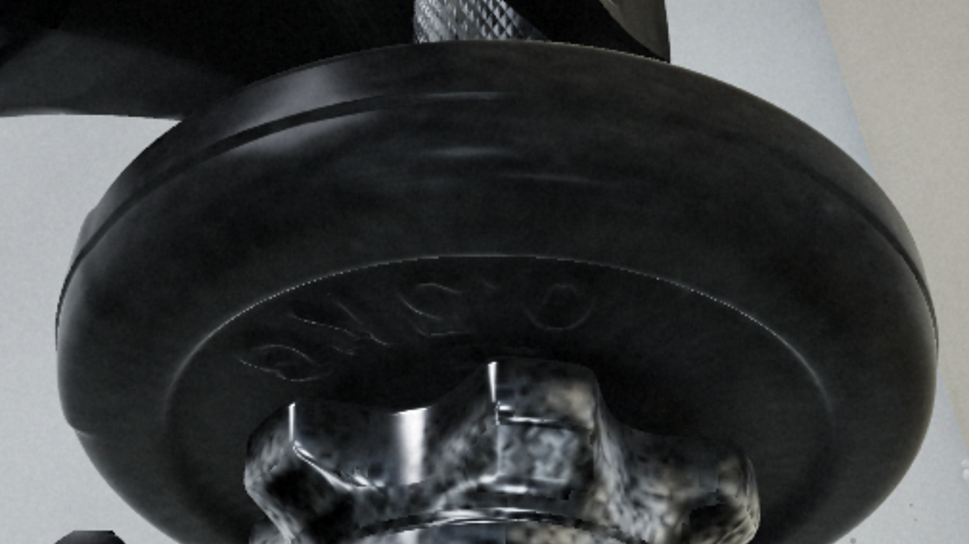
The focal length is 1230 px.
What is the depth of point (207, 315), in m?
0.109
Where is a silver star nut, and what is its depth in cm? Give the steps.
Position in the image: (629, 541)
Edges: (266, 514), (754, 533)
Span in pixels = √((754 - 266)² + (533 - 514)²) = 488 px
True span ≈ 4.8 cm
Distance = focal length × true span / span in pixels = 1230 × 4.8 / 488 = 12.1 cm
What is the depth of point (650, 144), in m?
0.098
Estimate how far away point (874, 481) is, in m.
0.134
